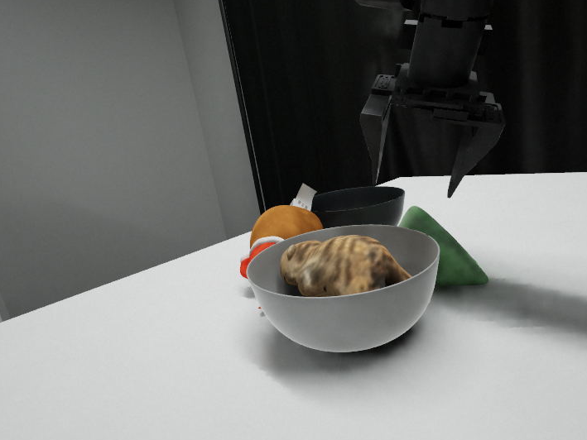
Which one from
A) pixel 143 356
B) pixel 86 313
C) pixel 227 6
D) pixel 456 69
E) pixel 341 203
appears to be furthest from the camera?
pixel 227 6

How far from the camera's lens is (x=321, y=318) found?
0.777 feet

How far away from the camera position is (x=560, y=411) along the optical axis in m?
0.193

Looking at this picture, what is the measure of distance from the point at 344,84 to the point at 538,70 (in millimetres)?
700

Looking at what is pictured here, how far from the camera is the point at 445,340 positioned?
10.72 inches

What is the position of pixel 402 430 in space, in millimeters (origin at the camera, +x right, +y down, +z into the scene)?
(65, 125, 200)

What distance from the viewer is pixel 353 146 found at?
4.882ft

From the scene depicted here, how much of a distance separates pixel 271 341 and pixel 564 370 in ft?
0.725

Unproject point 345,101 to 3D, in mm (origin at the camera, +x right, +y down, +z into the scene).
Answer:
(224, -507, 1448)

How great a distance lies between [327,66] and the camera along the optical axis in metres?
1.438

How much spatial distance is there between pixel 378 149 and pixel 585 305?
225mm

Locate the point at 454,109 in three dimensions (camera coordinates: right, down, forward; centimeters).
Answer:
(14.3, -9.8, 29.7)

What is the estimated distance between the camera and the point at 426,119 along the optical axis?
46.54 inches

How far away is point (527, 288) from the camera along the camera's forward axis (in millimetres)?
326

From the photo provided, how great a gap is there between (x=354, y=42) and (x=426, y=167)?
563 millimetres

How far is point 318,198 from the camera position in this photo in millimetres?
613

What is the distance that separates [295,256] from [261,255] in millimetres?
40

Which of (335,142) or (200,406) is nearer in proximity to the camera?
(200,406)

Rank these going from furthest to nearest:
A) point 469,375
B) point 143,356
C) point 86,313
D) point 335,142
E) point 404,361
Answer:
point 335,142, point 86,313, point 143,356, point 404,361, point 469,375

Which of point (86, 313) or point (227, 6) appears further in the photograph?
point (227, 6)

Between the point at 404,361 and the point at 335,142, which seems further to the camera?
the point at 335,142

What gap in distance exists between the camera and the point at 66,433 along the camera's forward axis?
0.247 meters

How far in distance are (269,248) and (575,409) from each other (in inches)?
10.38
